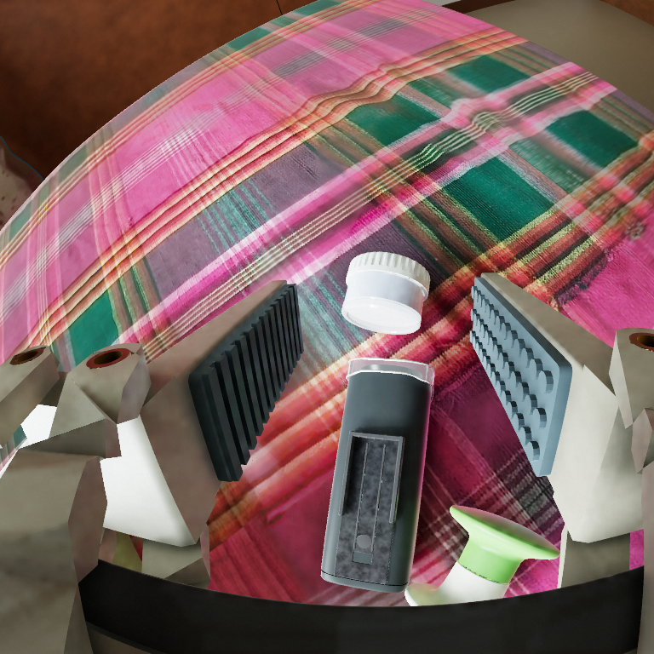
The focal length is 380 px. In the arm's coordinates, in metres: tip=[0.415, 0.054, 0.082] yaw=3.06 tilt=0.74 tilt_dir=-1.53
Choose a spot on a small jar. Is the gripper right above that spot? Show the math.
Small jar: pixel (376, 310)
Where the gripper would land: (400, 356)
Offset right in the picture ≈ -0.005 m
Offset up in the picture ≈ 0.008 m
Picture right, in the arm's axes = (cos(yaw), sin(yaw)) = (cos(3.06), sin(3.06)) = (-0.997, 0.082)
Picture up, in the arm's axes = (-sin(yaw), cos(yaw)) = (-0.082, -0.997)
Move = offset right × picture right + offset up × picture up = -0.005 × (-0.997, 0.082) + 0.008 × (-0.082, -0.997) = (0.004, -0.008) m
Target = tip + move = (0.415, 0.054) + (0.004, -0.008) = (0.419, 0.046) m
Length of the move = √(0.004² + (-0.008)²) = 0.009 m
Lined up (within 0.02 m)? 0.009 < 0.02, so yes
